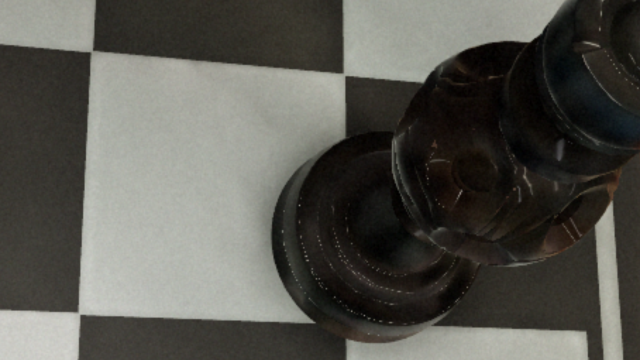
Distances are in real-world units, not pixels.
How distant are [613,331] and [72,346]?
0.278ft

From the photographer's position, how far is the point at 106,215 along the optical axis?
0.524ft

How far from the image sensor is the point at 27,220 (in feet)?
0.513

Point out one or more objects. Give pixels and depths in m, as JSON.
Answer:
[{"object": "dark rook", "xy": [444, 174], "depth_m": 0.120}]

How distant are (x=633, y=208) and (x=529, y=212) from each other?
0.074 meters

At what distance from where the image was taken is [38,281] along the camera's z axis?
155 mm

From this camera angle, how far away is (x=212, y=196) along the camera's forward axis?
0.541ft

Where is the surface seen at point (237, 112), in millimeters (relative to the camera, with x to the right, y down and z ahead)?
(-13, -10, 170)

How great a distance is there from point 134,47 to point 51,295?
40 mm

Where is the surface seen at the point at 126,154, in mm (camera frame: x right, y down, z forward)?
(-29, -4, 163)

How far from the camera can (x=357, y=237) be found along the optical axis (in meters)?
0.155

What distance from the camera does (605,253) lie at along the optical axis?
180 millimetres

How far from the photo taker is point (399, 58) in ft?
0.589

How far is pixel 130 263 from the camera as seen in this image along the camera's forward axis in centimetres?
15.9
